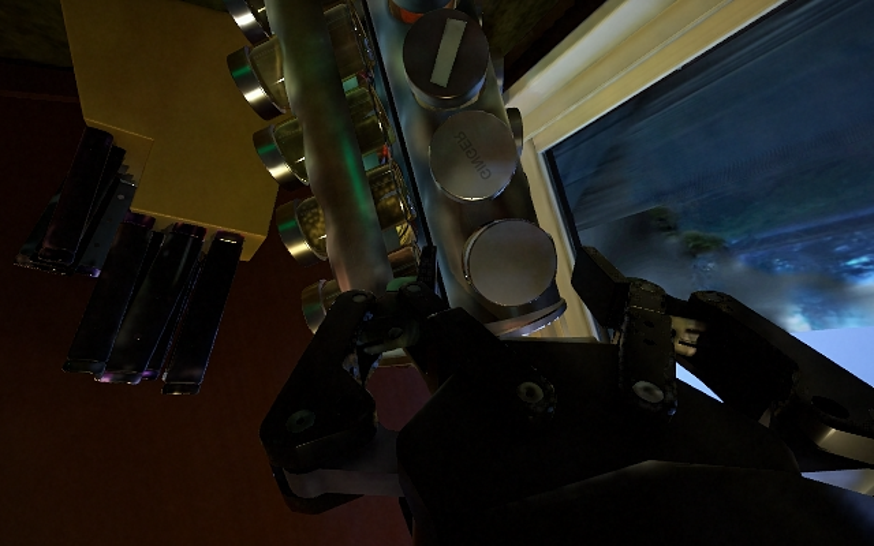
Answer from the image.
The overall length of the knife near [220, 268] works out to 5in.
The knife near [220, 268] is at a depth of 10in.
